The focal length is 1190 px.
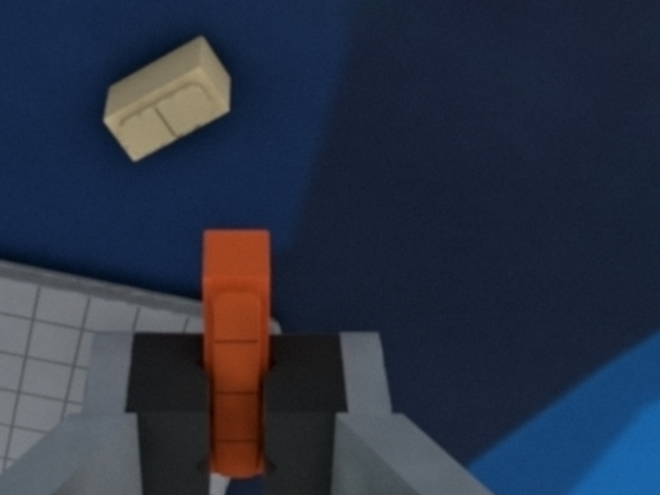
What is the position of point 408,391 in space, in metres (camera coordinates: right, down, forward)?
(0.013, 0.025, 0.207)

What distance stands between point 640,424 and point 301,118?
0.087 metres

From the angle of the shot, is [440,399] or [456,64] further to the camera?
[440,399]

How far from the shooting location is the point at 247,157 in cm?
17.9

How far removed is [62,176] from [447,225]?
60mm

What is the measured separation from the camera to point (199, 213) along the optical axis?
18.4 cm

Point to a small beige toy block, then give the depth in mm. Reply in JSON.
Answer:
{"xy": [138, 126], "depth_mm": 161}

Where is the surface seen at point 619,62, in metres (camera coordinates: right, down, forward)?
(0.041, -0.026, 0.174)

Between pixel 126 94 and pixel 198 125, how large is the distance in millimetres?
12

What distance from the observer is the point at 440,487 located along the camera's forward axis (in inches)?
4.92

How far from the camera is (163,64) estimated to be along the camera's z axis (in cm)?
16.6

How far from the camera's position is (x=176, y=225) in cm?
18.5

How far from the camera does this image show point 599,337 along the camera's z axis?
203 millimetres

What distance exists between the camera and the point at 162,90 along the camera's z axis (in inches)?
6.31

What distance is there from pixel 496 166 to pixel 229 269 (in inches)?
2.37

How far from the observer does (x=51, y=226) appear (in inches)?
7.22
